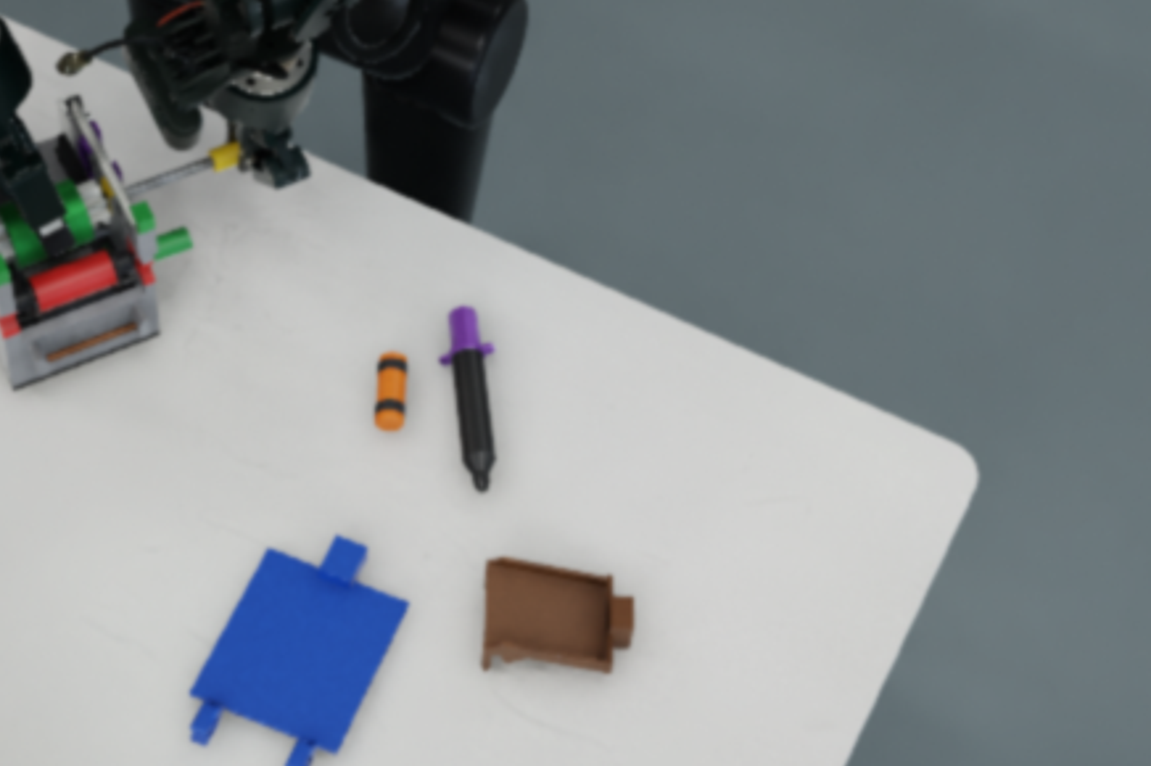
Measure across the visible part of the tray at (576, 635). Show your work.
True size ≈ 9.9 cm
Edges: (486, 613), (633, 617)
Size in the image = √((633 - 486)² + (617 - 613)²) = 147 px
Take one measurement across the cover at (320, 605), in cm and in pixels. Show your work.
True size ≈ 14.2 cm
Edges: (262, 726), (352, 541)
Size in the image = √((352 - 262)² + (726 - 541)²) = 206 px
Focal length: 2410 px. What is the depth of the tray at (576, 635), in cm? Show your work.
Distance = focal length × true size / size in the image = 2410 × 9.9 / 147 = 162.3 cm
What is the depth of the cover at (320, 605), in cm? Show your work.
Distance = focal length × true size / size in the image = 2410 × 14.2 / 206 = 166.1 cm
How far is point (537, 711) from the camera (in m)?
1.606
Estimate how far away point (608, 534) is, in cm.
169.4
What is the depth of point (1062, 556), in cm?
256.8
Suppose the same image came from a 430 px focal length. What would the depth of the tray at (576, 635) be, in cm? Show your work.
Distance = focal length × true size / size in the image = 430 × 9.9 / 147 = 29.0 cm
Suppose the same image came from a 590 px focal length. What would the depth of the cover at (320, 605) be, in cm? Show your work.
Distance = focal length × true size / size in the image = 590 × 14.2 / 206 = 40.7 cm
